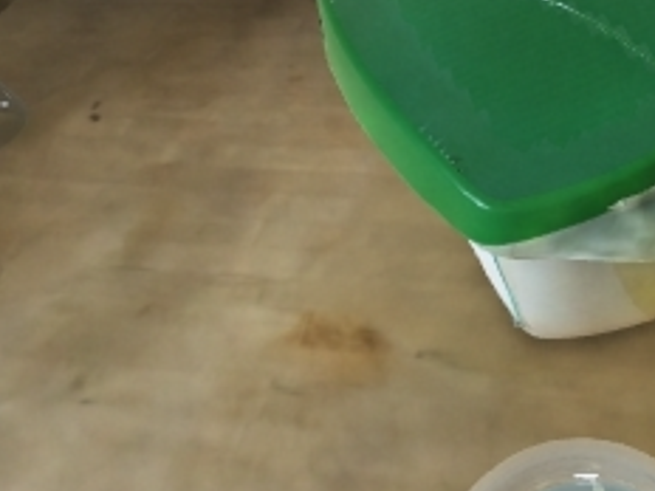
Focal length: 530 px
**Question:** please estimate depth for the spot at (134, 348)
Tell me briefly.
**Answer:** Its depth is about 41.6 centimetres.

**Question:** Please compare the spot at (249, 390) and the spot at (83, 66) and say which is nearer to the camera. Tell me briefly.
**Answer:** That would be the spot at (249, 390).

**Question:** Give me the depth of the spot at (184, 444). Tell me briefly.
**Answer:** Close to 36.6 centimetres.

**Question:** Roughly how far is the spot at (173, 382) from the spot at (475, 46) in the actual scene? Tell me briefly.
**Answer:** I'd say 30.8 centimetres.

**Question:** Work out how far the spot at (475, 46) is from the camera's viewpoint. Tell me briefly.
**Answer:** It's 14.6 centimetres away.

